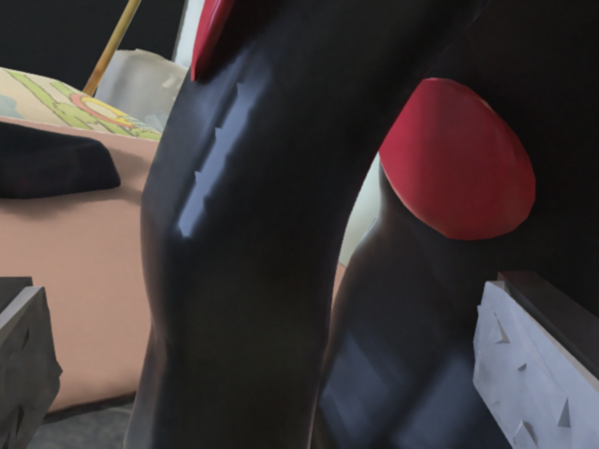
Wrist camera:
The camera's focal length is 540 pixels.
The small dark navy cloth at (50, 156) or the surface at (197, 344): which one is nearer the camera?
surface at (197, 344)
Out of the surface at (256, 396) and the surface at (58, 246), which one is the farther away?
surface at (58, 246)
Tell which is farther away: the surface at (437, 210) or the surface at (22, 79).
surface at (22, 79)
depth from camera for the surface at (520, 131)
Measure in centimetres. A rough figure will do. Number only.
9
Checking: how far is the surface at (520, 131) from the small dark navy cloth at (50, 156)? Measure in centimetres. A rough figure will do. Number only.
29
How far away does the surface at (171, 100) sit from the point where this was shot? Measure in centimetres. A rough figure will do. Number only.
138
